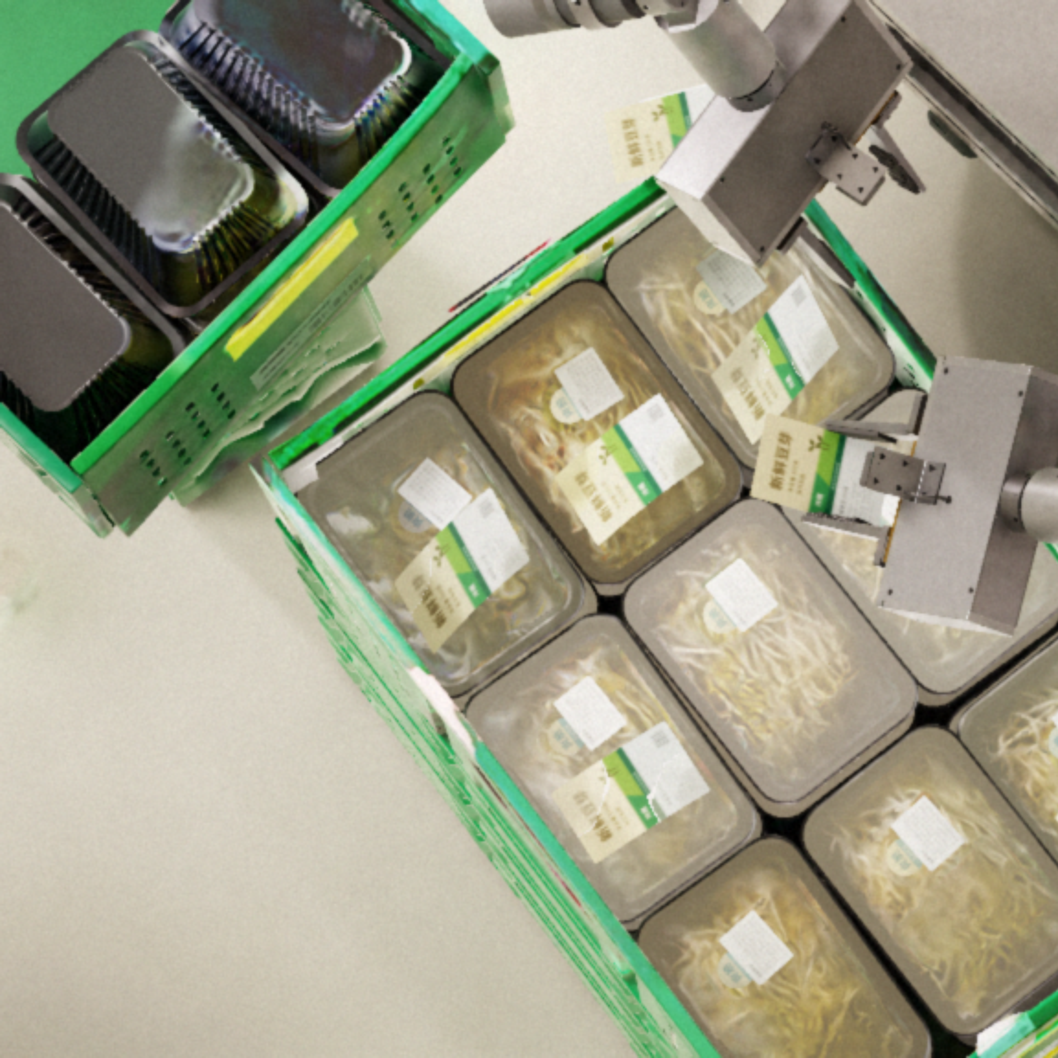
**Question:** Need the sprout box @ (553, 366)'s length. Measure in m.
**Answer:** 0.18m

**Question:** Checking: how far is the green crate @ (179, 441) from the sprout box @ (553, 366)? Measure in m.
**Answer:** 0.29m

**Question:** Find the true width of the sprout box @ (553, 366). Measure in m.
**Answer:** 0.13m

